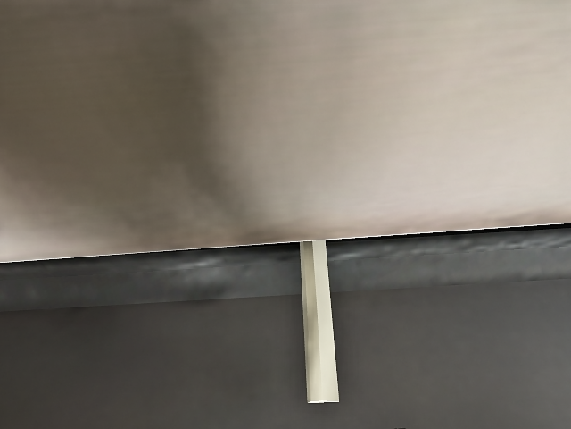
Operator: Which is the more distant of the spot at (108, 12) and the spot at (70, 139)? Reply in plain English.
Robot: The spot at (70, 139) lies farther out.
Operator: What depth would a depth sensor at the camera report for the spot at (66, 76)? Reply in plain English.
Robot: Close to 87 mm.
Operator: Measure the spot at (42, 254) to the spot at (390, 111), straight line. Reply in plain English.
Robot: Around 99 mm.
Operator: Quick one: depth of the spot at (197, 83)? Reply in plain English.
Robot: Estimated at 89 mm.
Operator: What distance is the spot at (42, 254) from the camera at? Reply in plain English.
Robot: It's about 129 mm away.
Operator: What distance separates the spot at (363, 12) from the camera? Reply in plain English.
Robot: I'd say 80 mm.
